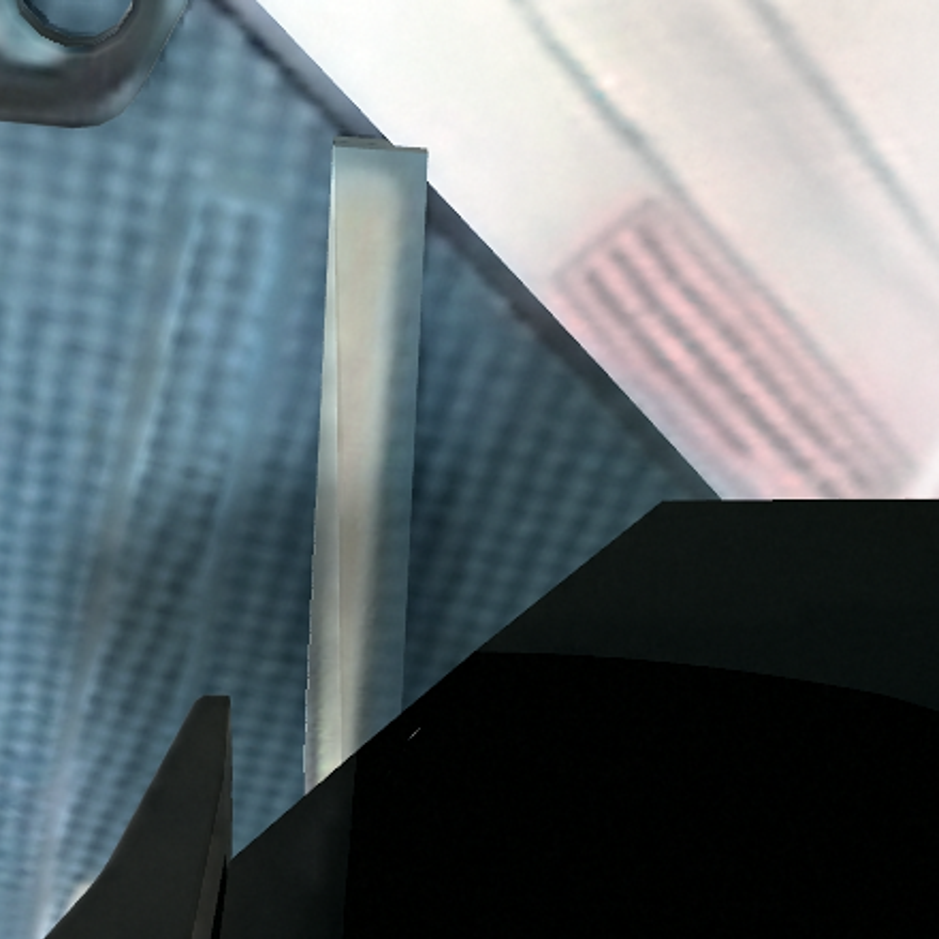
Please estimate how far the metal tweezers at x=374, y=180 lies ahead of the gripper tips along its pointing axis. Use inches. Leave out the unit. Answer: 0.8
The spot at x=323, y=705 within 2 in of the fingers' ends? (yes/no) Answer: yes
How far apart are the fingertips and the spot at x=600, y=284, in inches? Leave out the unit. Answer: 2.0
